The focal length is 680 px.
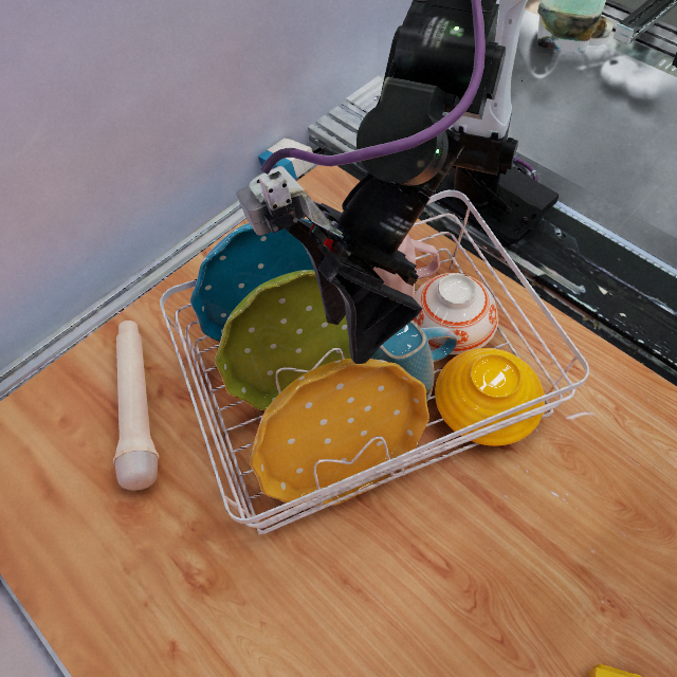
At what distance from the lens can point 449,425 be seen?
777 millimetres

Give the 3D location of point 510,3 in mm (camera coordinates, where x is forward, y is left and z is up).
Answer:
(707, -180, 350)

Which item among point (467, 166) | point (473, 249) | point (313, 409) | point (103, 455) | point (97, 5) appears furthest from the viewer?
point (473, 249)

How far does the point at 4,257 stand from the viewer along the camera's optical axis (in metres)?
0.852

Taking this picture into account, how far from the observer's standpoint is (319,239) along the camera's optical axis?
1.787 ft

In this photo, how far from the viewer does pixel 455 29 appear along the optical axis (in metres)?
0.510

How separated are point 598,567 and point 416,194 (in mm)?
449

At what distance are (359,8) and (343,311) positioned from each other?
2.043 ft

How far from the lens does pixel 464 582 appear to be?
2.339ft

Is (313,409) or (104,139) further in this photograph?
(104,139)

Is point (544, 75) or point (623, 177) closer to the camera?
point (623, 177)

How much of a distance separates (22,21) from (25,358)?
45.7cm

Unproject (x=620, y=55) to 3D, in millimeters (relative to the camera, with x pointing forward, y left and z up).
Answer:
(1162, -485, 487)

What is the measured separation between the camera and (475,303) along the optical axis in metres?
0.815

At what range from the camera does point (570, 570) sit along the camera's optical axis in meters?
0.712

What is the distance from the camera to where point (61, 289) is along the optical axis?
37.38 inches

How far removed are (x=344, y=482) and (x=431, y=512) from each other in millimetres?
145

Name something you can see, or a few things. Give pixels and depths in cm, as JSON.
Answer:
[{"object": "white wire dish rack", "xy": [397, 460], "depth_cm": 67.2}, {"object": "pale pink cylinder", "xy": [131, 456], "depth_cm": 76.2}]
